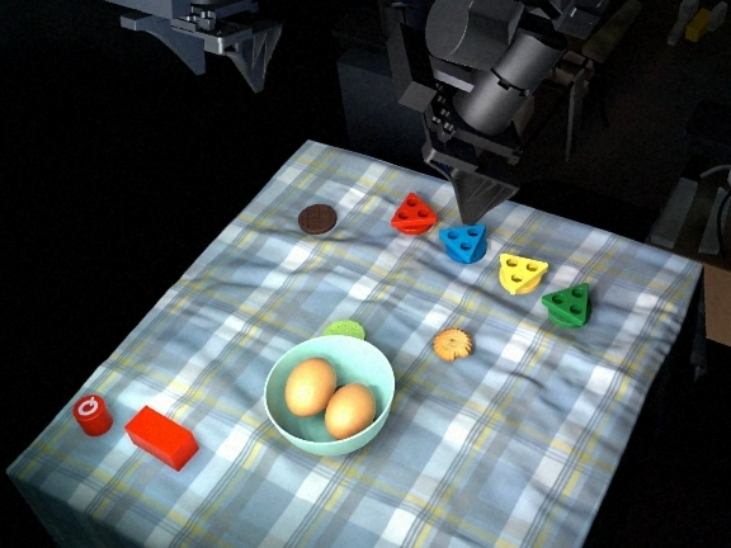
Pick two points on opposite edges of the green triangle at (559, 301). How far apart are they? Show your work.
True size: about 4.6 cm
Edge pixels: (542, 300), (587, 305)
Apparent size = sqrt((587 - 542)^2 + (305 - 300)^2) = 45 px
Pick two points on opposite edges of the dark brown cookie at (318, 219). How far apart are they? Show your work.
True size: about 4.5 cm
Edge pixels: (298, 219), (337, 219)
Apparent size = 337 - 298 = 39 px
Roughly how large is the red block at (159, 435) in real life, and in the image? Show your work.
True size: about 6.5 cm
Edge pixels: (132, 418), (191, 456)
Apparent size = sqrt((191 - 132)^2 + (456 - 418)^2) = 70 px
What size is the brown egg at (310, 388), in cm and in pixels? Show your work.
True size: about 5.3 cm
Edge pixels: (310, 357), (310, 415)
Apparent size = 415 - 357 = 58 px
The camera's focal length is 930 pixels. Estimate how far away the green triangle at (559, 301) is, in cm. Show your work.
Distance from the camera = focal length * true size / apparent size = 930 * 4.6 / 45 = 95.1 cm
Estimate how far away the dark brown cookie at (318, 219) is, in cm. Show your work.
Distance from the camera = focal length * true size / apparent size = 930 * 4.5 / 39 = 107.3 cm
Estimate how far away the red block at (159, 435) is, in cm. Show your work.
Distance from the camera = focal length * true size / apparent size = 930 * 6.5 / 70 = 86.4 cm
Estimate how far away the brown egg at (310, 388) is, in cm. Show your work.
Distance from the camera = focal length * true size / apparent size = 930 * 5.3 / 58 = 85.0 cm
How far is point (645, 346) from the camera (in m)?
0.920
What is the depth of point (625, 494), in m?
0.944
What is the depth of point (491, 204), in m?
0.908
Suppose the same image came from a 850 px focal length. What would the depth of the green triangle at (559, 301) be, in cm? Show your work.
Distance from the camera = focal length * true size / apparent size = 850 * 4.6 / 45 = 86.9 cm
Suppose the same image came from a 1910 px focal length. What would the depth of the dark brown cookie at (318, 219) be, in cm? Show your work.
Distance from the camera = focal length * true size / apparent size = 1910 * 4.5 / 39 = 220.4 cm
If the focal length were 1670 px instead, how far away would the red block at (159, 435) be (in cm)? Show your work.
Distance from the camera = focal length * true size / apparent size = 1670 * 6.5 / 70 = 155.1 cm
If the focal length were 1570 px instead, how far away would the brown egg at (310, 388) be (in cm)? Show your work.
Distance from the camera = focal length * true size / apparent size = 1570 * 5.3 / 58 = 143.5 cm
